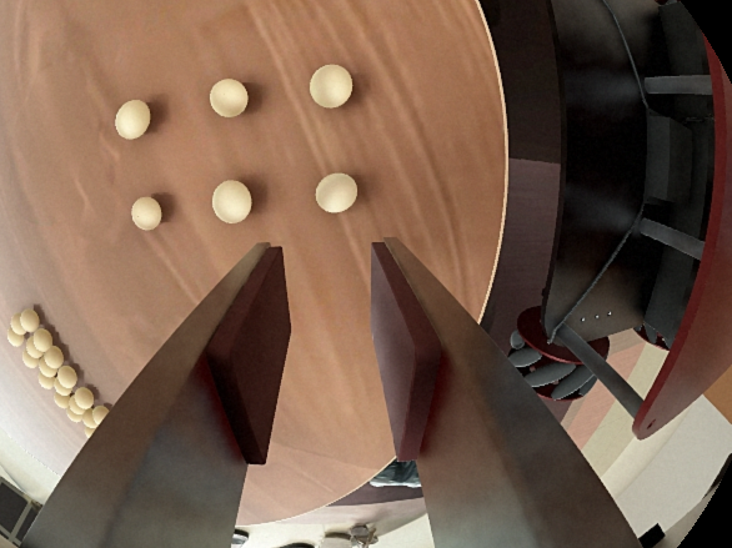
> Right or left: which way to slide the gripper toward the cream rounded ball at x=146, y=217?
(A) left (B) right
A
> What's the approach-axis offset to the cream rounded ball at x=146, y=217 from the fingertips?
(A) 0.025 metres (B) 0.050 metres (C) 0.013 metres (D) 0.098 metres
A
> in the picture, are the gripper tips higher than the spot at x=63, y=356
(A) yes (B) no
A
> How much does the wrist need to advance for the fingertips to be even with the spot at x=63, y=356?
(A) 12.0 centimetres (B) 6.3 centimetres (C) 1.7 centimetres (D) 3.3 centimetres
D
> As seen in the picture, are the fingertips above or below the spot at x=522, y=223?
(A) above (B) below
B
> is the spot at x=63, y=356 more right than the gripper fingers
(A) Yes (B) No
B
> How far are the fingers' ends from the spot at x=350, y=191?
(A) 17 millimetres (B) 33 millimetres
B
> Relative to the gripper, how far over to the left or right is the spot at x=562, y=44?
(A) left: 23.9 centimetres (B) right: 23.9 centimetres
B
